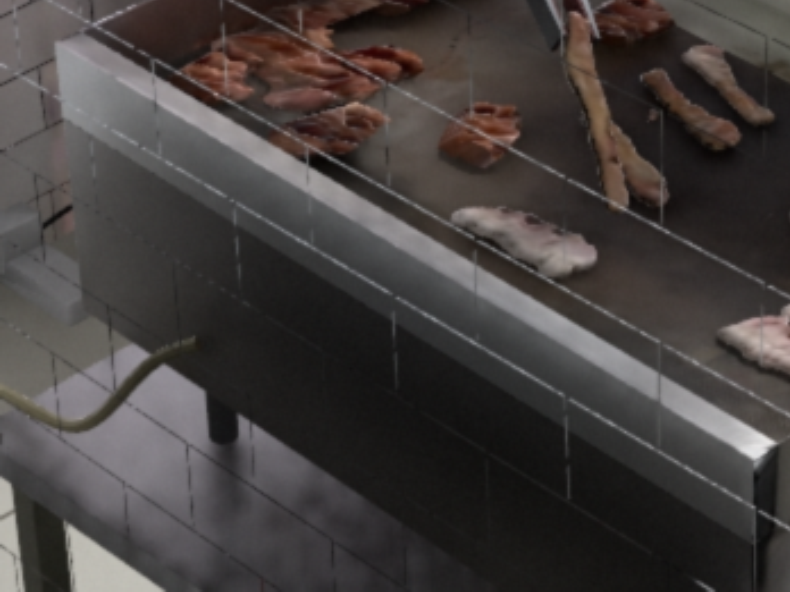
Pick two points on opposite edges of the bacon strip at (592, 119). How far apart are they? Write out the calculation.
Physical size ≈ 18.2 cm
Edge pixels: (569, 13), (614, 213)
Size in pixels = sqrt((614 - 569)^2 + (213 - 13)^2) = 205 px
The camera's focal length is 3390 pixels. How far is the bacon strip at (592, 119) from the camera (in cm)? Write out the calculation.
Distance = focal length * physical size / size in pixels = 3390 * 18.2 / 205 = 301.0 cm
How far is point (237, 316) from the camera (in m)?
3.089
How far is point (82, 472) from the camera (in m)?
3.296
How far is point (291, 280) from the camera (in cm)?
299.8
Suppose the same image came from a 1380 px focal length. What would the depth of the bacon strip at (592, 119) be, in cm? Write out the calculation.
Distance = focal length * physical size / size in pixels = 1380 * 18.2 / 205 = 122.5 cm
